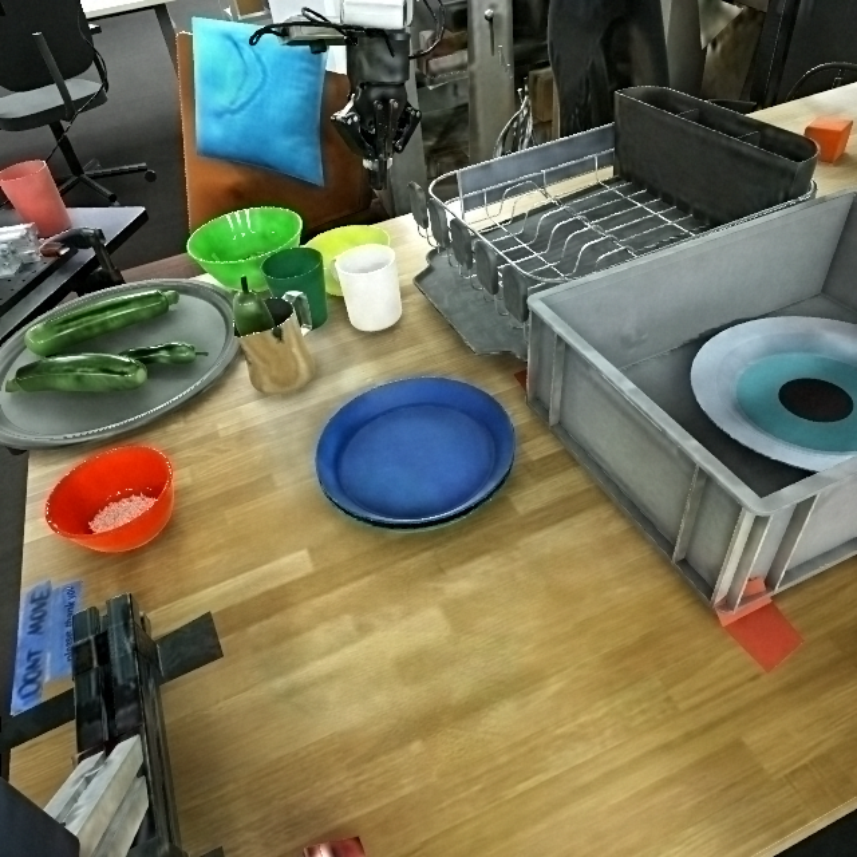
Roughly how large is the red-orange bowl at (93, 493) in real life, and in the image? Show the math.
Physical size: about 10.9 cm
Edge pixels: (48, 498), (172, 498)
Size in the image = 172 - 48 = 124 px
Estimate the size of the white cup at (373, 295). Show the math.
Physical size: about 10.4 cm
Edge pixels: (357, 246), (384, 328)
Size in the image = sqrt((384 - 357)^2 + (328 - 246)^2) = 86 px
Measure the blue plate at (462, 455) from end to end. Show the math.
Physical size: about 18.8 cm
Edge pixels: (316, 450), (515, 450)
Size in the image = 515 - 316 = 199 px
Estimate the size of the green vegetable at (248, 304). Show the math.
Physical size: about 5.4 cm
Edge pixels: (241, 282), (257, 331)
Size in the image = sqrt((257 - 241)^2 + (331 - 282)^2) = 52 px
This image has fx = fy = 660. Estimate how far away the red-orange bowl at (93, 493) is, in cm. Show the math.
Depth = focal length * physical size / size in the image = 660 * 10.9 / 124 = 58.0 cm
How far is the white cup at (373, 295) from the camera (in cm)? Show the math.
Depth = focal length * physical size / size in the image = 660 * 10.4 / 86 = 79.8 cm
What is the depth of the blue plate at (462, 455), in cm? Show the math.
Depth = focal length * physical size / size in the image = 660 * 18.8 / 199 = 62.4 cm
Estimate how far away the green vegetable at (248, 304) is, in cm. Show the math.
Depth = focal length * physical size / size in the image = 660 * 5.4 / 52 = 68.5 cm
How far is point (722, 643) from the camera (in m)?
0.474
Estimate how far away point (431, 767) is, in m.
0.435
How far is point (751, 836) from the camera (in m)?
0.387
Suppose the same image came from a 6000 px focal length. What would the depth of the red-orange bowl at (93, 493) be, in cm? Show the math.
Depth = focal length * physical size / size in the image = 6000 * 10.9 / 124 = 527.4 cm
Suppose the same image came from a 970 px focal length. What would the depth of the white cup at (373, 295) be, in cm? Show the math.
Depth = focal length * physical size / size in the image = 970 * 10.4 / 86 = 117.3 cm
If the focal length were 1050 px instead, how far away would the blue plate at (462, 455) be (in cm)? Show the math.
Depth = focal length * physical size / size in the image = 1050 * 18.8 / 199 = 99.2 cm
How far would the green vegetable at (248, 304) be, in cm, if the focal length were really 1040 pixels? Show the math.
Depth = focal length * physical size / size in the image = 1040 * 5.4 / 52 = 108.0 cm
